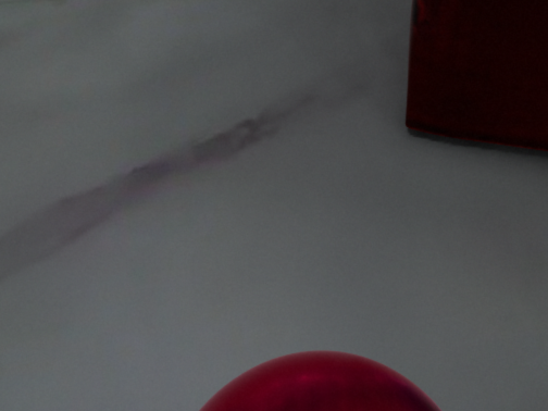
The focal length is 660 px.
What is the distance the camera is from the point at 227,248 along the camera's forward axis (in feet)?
1.271

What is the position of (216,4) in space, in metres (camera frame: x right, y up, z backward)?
(-0.043, 0.153, -0.506)

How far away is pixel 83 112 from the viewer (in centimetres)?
45.1

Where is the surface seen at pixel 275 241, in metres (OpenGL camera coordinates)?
(0.001, -0.021, -0.388)

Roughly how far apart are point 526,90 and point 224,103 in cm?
19.5

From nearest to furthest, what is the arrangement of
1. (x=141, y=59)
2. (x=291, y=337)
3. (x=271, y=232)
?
1. (x=291, y=337)
2. (x=271, y=232)
3. (x=141, y=59)

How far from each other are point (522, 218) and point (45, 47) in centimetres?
35.0

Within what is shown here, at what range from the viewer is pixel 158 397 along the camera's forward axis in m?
0.342

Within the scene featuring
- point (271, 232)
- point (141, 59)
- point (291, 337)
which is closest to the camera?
point (291, 337)

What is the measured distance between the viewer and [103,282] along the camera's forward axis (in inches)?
14.95

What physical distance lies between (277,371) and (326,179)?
0.263 metres

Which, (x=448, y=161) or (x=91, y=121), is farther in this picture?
(x=91, y=121)

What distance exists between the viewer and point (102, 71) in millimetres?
472

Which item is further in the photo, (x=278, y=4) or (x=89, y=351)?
(x=278, y=4)

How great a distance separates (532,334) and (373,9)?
272 millimetres

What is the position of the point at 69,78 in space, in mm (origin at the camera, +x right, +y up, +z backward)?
(-141, 88, -469)

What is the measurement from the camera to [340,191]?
40.5 cm

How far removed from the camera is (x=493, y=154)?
1.362ft

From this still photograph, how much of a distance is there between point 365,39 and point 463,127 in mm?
114

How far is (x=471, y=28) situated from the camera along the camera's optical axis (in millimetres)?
352

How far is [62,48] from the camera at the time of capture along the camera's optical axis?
0.486m

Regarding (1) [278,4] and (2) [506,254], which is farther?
(1) [278,4]

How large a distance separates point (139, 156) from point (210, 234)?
76 mm
